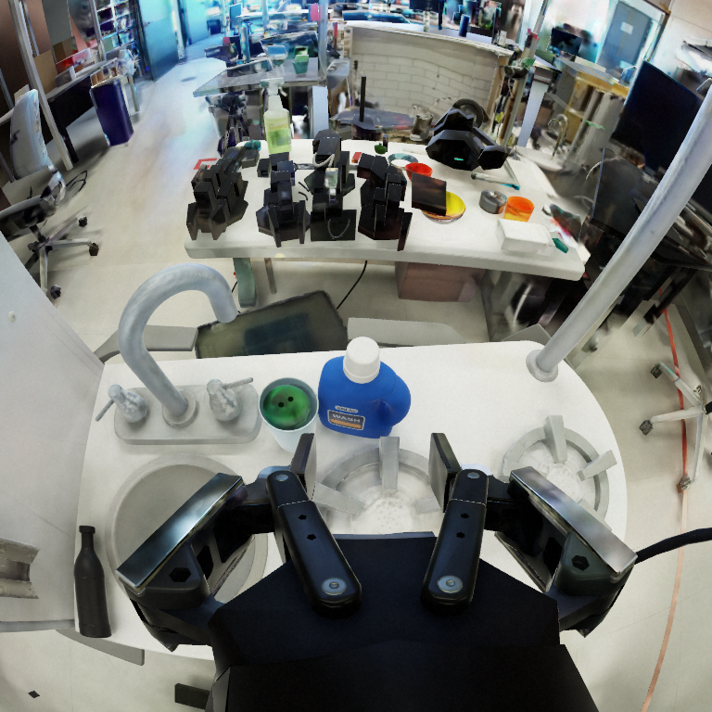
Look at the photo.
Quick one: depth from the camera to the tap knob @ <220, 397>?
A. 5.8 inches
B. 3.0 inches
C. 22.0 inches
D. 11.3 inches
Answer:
D
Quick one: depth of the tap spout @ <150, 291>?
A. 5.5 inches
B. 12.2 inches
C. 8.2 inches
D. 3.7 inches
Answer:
C
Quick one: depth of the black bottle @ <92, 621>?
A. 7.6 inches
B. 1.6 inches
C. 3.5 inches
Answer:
A
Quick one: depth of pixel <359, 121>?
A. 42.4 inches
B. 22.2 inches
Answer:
A
